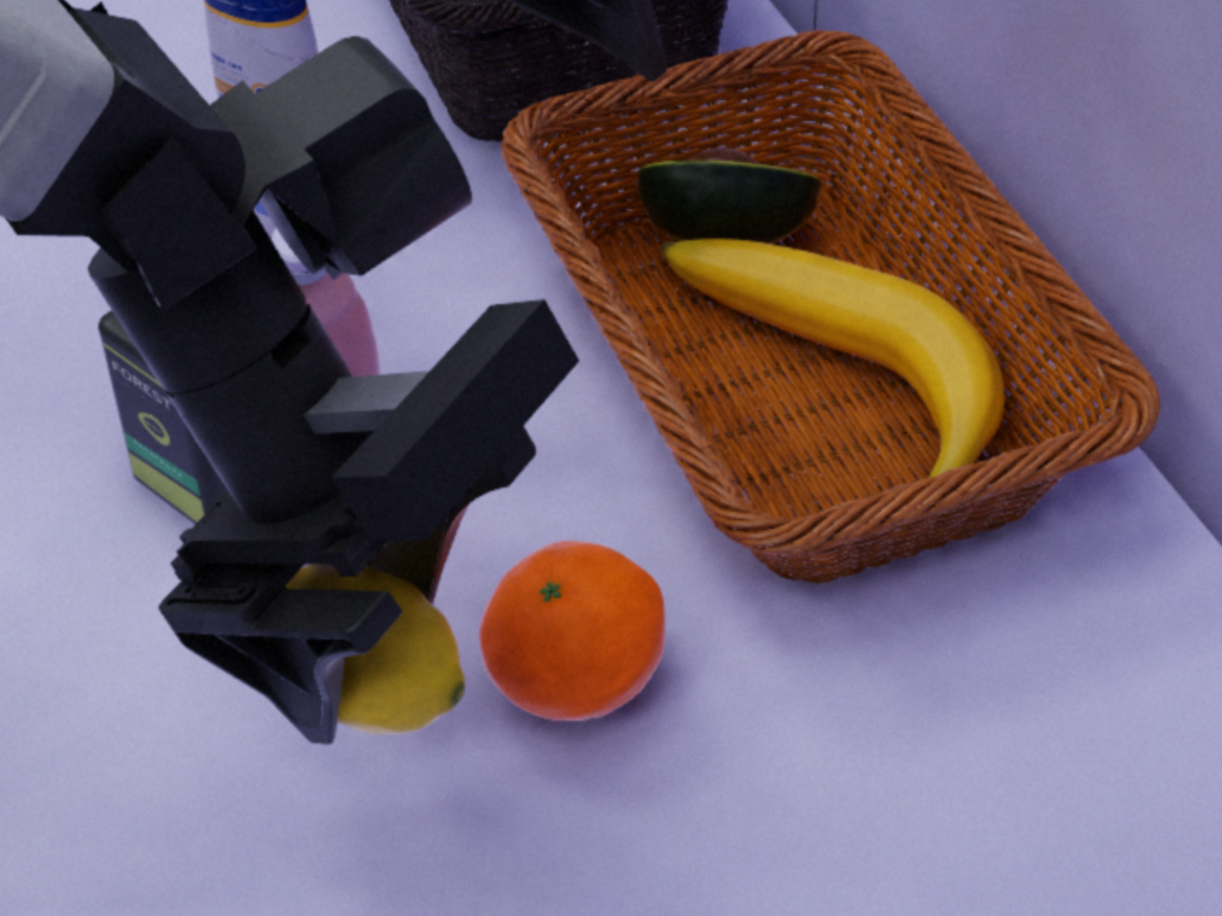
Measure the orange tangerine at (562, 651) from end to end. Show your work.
Real size ≈ 7.1 cm
Edge pixels: (530, 711), (617, 551)
Apparent size = sqrt((617 - 530)^2 + (711 - 551)^2) = 182 px
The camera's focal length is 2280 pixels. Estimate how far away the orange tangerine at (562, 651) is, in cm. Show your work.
Depth = focal length * real size / apparent size = 2280 * 7.1 / 182 = 88.9 cm
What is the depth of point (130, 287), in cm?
73.3
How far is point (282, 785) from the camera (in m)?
0.891
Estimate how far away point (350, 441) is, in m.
0.764
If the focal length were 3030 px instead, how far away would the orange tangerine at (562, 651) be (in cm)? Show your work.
Depth = focal length * real size / apparent size = 3030 * 7.1 / 182 = 118.2 cm
